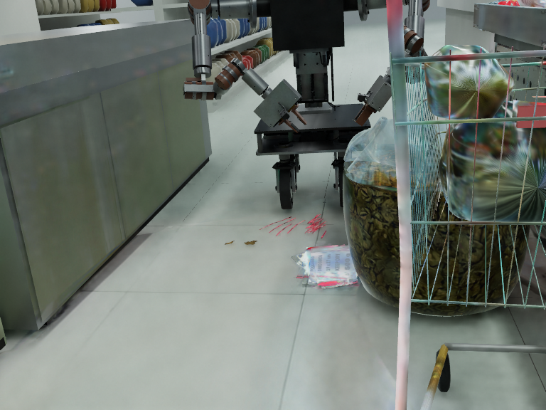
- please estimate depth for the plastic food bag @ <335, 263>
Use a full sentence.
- From the lens, the plastic food bag @ <335, 263> is about 1.99 metres away.
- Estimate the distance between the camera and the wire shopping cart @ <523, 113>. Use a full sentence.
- In camera coordinates, the wire shopping cart @ <523, 113> has a depth of 0.90 metres.
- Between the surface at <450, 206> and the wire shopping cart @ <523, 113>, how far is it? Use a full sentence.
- The actual distance between the wire shopping cart @ <523, 113> and the surface at <450, 206> is close to 0.23 metres.
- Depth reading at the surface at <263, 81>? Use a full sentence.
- The distance between the lens and the surface at <263, 81> is 1.92 metres.
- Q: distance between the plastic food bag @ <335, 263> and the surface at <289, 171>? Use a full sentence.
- As the crow flies, the plastic food bag @ <335, 263> to the surface at <289, 171> is 0.59 metres.
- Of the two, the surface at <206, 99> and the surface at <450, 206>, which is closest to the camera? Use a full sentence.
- Out of the surface at <206, 99> and the surface at <450, 206>, closest to the camera is the surface at <450, 206>.
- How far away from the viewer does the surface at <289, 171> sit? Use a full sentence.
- The z-distance from the camera to the surface at <289, 171> is 2.46 metres.
